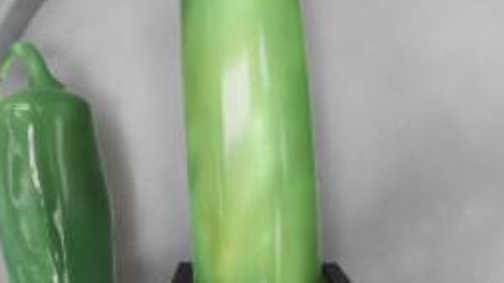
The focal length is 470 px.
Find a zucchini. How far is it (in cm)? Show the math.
Location: (275, 200)
Edges: (187, 171), (316, 163)
Apparent span = sqrt((316 - 187)^2 + (171 - 163)^2) = 129 px
True span ≈ 3.5 cm
Distance from the camera = focal length * true span / apparent span = 470 * 3.5 / 129 = 12.8 cm
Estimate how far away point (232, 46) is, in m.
0.116
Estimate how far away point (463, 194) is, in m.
0.153
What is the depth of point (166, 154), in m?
0.154
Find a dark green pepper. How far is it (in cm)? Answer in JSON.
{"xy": [64, 182], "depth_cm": 12.3}
